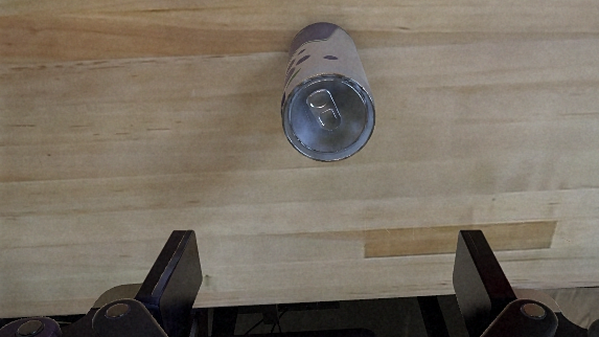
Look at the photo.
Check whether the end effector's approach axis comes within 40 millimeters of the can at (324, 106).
yes
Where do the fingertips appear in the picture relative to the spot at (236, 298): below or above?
above
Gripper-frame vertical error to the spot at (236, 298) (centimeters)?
down by 23.0 centimeters
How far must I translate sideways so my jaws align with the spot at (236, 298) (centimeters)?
left by 9.9 centimeters
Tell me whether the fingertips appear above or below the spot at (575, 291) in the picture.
above
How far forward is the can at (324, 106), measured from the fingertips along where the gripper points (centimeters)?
10.3 centimeters
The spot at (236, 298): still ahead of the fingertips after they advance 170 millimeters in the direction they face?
yes
